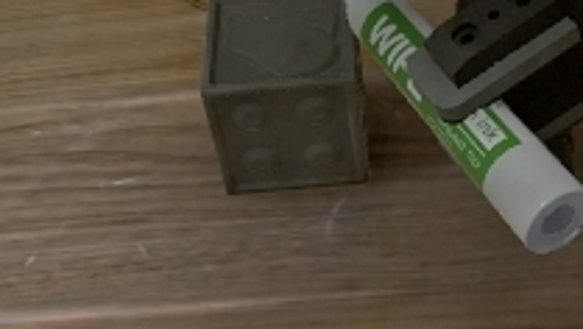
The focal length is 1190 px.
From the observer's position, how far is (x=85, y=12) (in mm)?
534

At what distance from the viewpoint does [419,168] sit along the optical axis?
44.1 cm

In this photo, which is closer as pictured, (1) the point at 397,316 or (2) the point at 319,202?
(1) the point at 397,316

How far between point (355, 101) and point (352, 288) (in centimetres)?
6.4

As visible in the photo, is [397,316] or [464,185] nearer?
[397,316]

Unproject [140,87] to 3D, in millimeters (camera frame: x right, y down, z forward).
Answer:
(-62, -32, 494)

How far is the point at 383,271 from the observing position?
409 millimetres

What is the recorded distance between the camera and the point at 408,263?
41.0 cm

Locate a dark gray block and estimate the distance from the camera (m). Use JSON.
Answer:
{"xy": [260, 87], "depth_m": 0.405}

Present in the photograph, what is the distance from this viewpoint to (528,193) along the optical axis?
0.841 ft

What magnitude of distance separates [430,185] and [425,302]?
5.4 cm

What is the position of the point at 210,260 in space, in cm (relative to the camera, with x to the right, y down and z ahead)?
(-2.8, 3.4, 42.4)

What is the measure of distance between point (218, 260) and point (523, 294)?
0.353ft

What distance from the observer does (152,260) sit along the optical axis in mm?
428

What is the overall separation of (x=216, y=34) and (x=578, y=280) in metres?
0.154

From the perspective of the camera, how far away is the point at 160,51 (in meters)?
0.509

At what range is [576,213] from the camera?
0.261m
